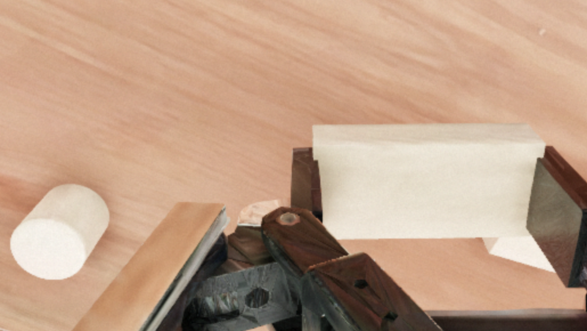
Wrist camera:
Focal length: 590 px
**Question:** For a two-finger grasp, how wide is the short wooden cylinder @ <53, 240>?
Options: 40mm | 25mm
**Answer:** 40mm

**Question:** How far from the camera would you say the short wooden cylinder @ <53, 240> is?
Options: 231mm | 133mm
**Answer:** 231mm

